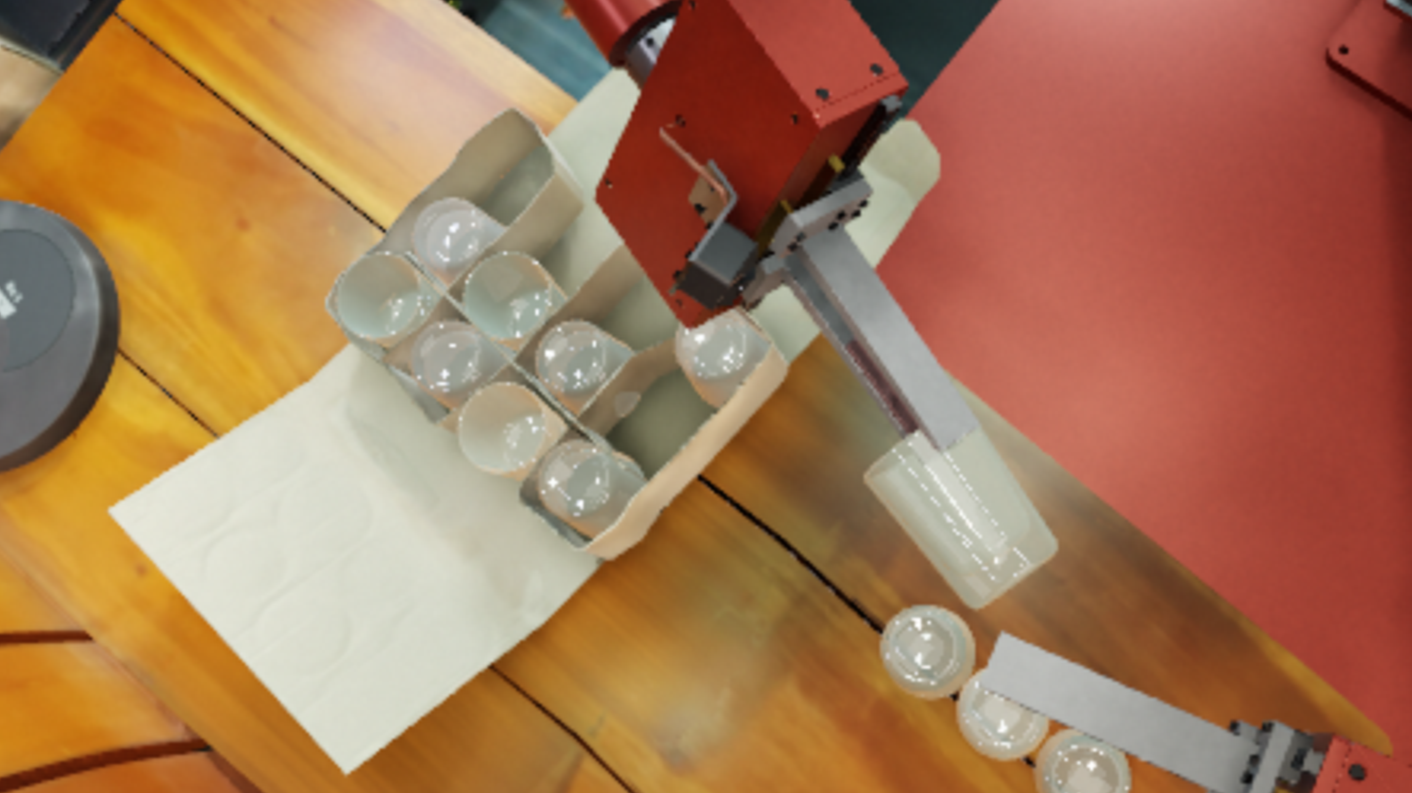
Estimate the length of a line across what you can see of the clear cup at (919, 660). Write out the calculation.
True size: about 5.0 cm
Opposite edges: (896, 684), (962, 618)
Size in the image = sqrt((962 - 896)^2 + (684 - 618)^2) = 93 px
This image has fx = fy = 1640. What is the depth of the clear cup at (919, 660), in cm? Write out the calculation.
Distance from the camera = focal length * true size / size in the image = 1640 * 5.0 / 93 = 88.2 cm
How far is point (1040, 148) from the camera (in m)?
1.106
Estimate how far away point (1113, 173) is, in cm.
109.5
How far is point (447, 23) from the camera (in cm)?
100.3
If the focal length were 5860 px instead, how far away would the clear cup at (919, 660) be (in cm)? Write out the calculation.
Distance from the camera = focal length * true size / size in the image = 5860 * 5.0 / 93 = 315.1 cm
